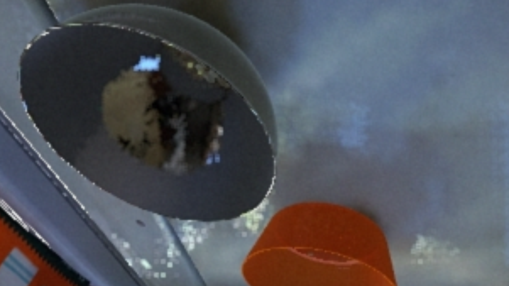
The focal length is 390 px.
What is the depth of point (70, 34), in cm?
17.5
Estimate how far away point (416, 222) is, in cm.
28.8
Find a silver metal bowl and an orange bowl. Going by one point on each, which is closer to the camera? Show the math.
Silver metal bowl: pixel (87, 78), depth ~ 20.6 cm
Orange bowl: pixel (354, 242), depth ~ 25.9 cm
Depths: 20.6 < 25.9
Answer: silver metal bowl
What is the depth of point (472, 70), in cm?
18.9
